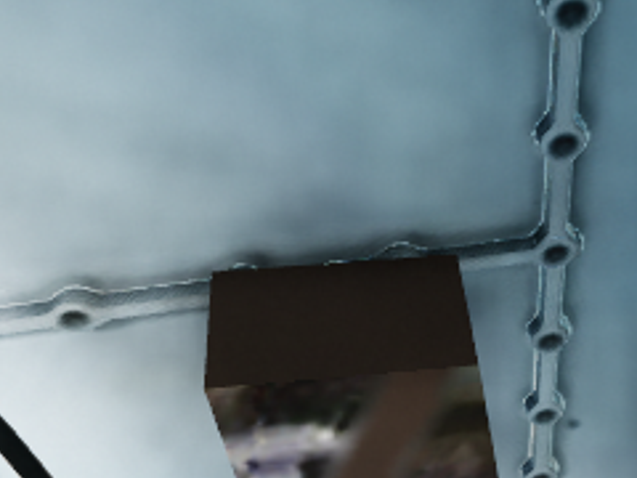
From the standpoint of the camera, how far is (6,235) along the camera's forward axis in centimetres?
13.3

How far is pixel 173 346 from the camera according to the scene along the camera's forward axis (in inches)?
5.88

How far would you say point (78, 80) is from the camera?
0.12 m

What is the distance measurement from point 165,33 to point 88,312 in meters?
0.04

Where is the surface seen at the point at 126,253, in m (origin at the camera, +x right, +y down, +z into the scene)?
(-0.025, 0.002, 0.136)

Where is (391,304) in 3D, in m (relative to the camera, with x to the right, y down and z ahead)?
(0.010, 0.008, 0.130)

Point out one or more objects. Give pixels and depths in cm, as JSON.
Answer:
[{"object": "brown rectangular block", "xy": [407, 455], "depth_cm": 13.2}]

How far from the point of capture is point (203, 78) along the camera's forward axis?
0.12 meters

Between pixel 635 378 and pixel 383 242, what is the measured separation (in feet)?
0.18

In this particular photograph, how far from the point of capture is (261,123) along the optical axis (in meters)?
0.12

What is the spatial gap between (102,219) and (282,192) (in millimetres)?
23

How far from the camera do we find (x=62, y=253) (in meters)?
0.14

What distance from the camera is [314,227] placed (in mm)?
135

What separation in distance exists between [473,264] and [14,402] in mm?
70

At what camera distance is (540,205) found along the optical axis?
135mm
